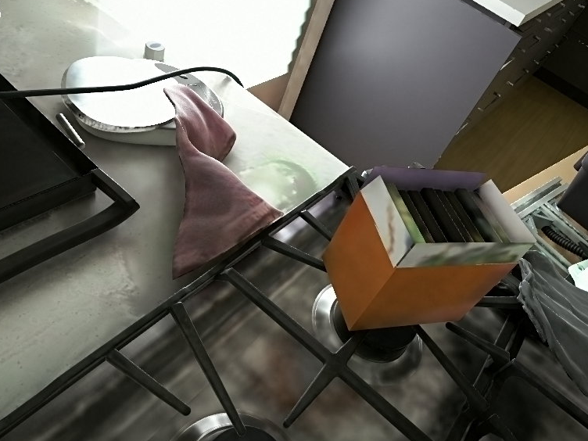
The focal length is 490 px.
What distance is there between the black griddle tray near (37, 156) and the surface at (434, 51) (inches)? Leave out the unit. Answer: 58.9
What distance is there between the orange box near (449, 267) and the pink cloth near (207, 232) (inches)? Leave out the unit. Answer: 9.0
What distance is there between the surface at (374, 194) and the surface at (509, 12) (inches)? Leave out the unit. Answer: 55.9
What distance is there between the surface at (42, 67) and the surface at (421, 17) (inches)? Leave out the unit. Answer: 54.0
